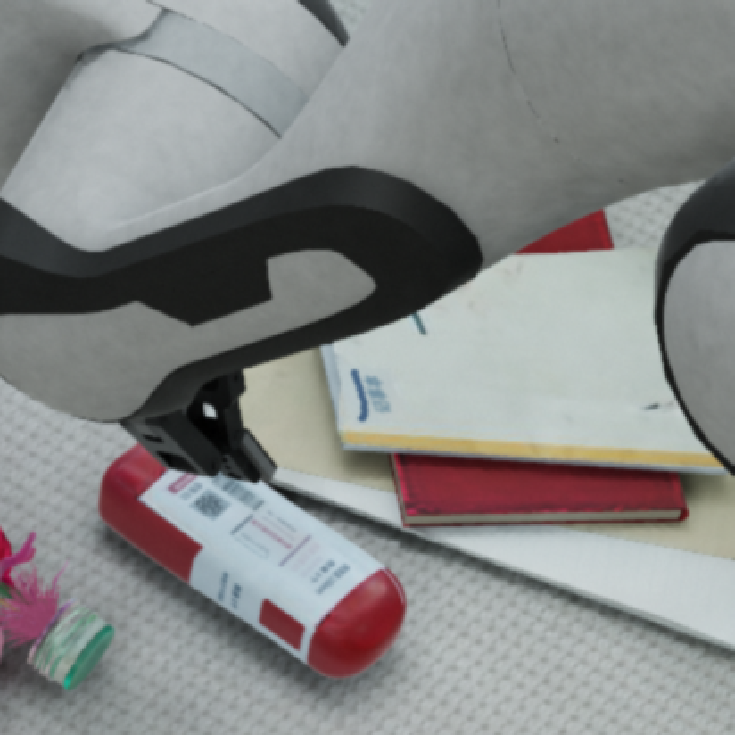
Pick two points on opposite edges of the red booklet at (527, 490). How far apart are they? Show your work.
Actual size ~ 14.7 cm
Edge pixels: (396, 490), (683, 490)
Size in the image = 683 - 396 = 287 px
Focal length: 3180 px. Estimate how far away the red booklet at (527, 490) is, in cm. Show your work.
Distance from the camera = focal length * actual size / size in the image = 3180 * 14.7 / 287 = 162.9 cm
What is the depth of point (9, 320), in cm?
111.3
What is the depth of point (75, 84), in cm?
113.9
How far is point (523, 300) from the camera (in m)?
1.65
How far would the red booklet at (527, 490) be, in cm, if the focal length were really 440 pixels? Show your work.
Distance from the camera = focal length * actual size / size in the image = 440 * 14.7 / 287 = 22.5 cm
